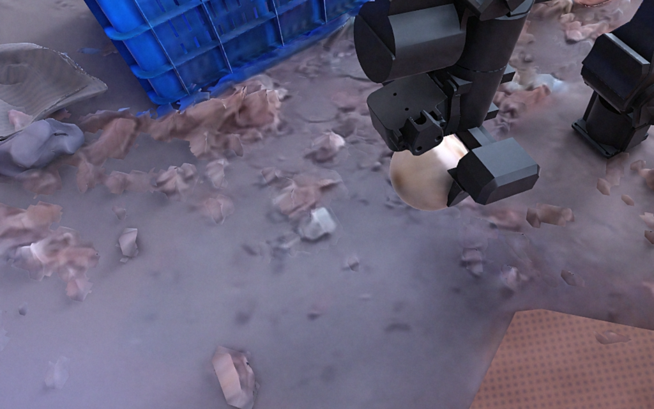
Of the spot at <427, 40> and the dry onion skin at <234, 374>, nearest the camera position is the spot at <427, 40>.
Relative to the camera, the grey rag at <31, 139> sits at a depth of 712 mm.
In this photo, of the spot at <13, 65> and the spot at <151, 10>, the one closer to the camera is the spot at <151, 10>.
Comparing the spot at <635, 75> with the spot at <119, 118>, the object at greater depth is the spot at <119, 118>.
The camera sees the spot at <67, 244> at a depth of 682 mm.
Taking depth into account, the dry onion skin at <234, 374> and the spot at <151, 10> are 460 mm apart.
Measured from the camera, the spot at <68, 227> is 704 mm away.
